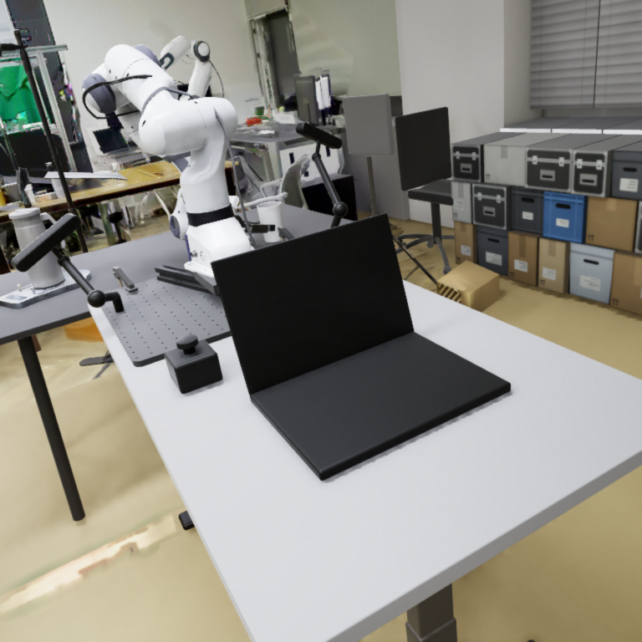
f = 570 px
farther of the emergency stop box at pixel x=191, y=363 and the spot at x=333, y=501: emergency stop box at pixel x=191, y=363
more remote of the spot at x=508, y=486 and the laptop at pixel x=366, y=372: laptop at pixel x=366, y=372
more distant: the spot at x=367, y=221 or the spot at x=154, y=338: spot at x=154, y=338
lens-to-spot at x=631, y=455 distance (inches): 28.5
nearer the camera, the spot at x=288, y=616 or the spot at x=418, y=520: spot at x=288, y=616
straight-line distance the emergency stop box at pixel x=191, y=363 to the laptop at pixel x=366, y=372 (inches): 12.0
